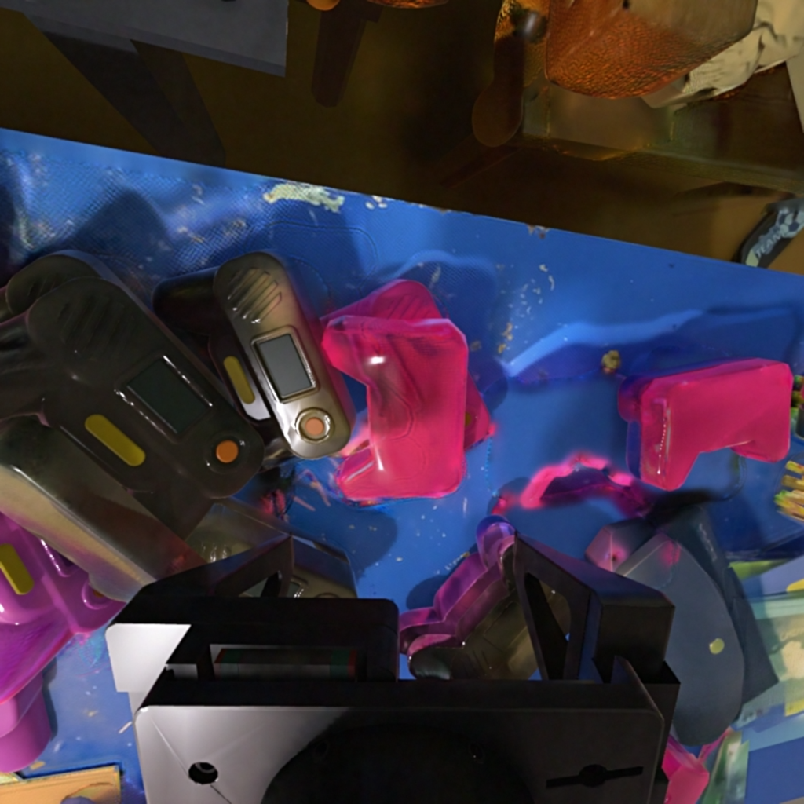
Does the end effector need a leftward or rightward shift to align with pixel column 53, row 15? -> left
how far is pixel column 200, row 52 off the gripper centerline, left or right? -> left: 9.6 centimeters
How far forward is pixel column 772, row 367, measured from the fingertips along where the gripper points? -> about 12.5 centimeters
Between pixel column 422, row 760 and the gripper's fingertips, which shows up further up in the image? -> the gripper's fingertips
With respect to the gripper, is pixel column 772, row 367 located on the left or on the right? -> right
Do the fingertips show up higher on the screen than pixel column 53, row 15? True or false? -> false
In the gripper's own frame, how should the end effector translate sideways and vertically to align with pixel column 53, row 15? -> left: 15.3 centimeters, up: 22.4 centimeters
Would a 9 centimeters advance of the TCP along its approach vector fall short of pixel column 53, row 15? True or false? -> false
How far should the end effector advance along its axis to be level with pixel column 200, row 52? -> about 7.6 centimeters
